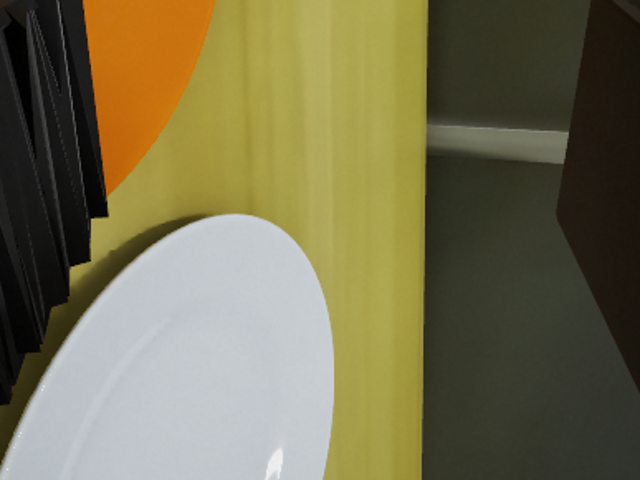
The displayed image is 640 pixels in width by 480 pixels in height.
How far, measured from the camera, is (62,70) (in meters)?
0.073

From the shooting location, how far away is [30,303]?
6.8 centimetres

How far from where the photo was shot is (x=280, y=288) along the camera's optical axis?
23.2 cm

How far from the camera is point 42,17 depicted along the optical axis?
70mm

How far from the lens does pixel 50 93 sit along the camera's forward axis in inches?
2.81

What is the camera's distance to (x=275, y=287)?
0.230 metres

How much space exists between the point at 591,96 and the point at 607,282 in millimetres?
19

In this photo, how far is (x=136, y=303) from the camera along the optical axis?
17.4 centimetres

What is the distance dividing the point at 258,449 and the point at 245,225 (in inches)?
3.14

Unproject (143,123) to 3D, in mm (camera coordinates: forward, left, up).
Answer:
(158, 37, 24)

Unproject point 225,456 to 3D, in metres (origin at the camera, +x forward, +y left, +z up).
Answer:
(0.229, 0.027, -0.062)

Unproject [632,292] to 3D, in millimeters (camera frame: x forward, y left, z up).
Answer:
(66, -27, -4)

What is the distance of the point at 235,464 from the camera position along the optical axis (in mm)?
235

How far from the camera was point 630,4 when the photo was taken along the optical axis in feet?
0.227

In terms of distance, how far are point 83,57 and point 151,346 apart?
0.399 feet

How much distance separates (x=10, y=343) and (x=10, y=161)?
0.016m

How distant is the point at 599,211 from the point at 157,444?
153 millimetres
